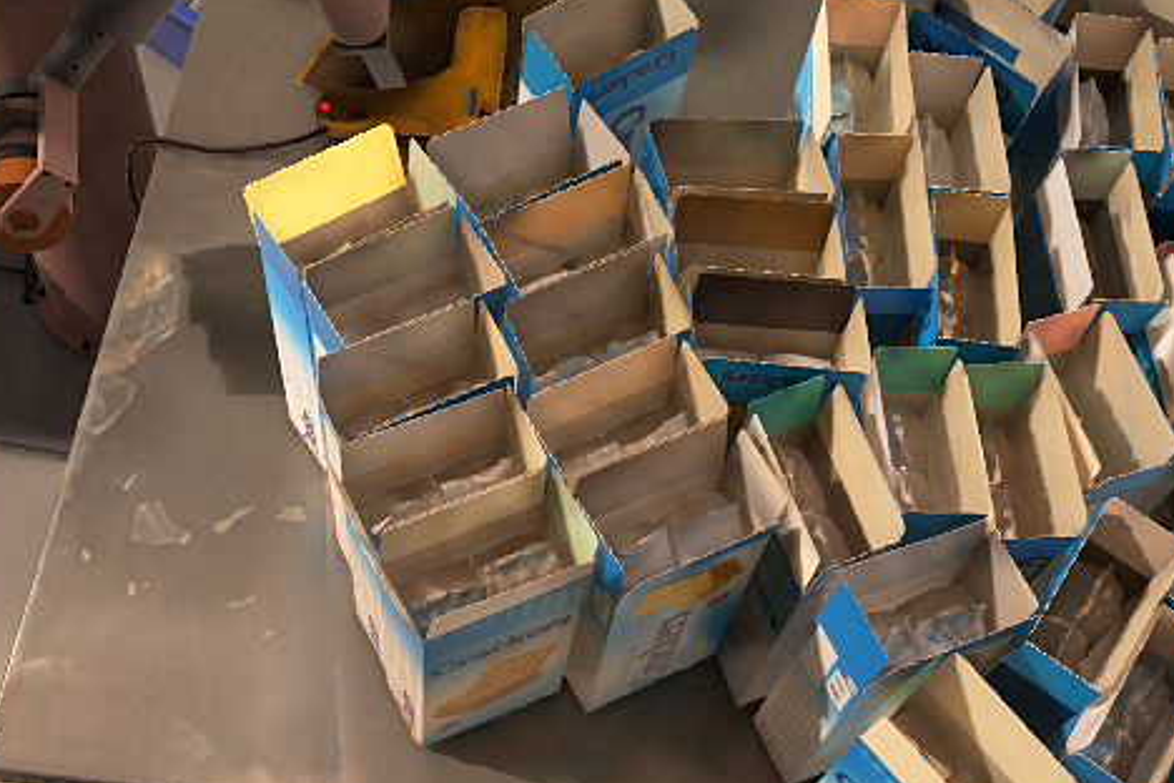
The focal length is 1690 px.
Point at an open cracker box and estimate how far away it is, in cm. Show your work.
Pixel: (949, 89)
Endpoints: (958, 55), (958, 192)
Apparent size = 192 - 55 = 137 px
True size ~ 10.4 cm
Depth = focal length * true size / apparent size = 1690 * 10.4 / 137 = 128.3 cm
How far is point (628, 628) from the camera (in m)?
1.114
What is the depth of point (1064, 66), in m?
1.228
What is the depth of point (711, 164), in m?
1.184
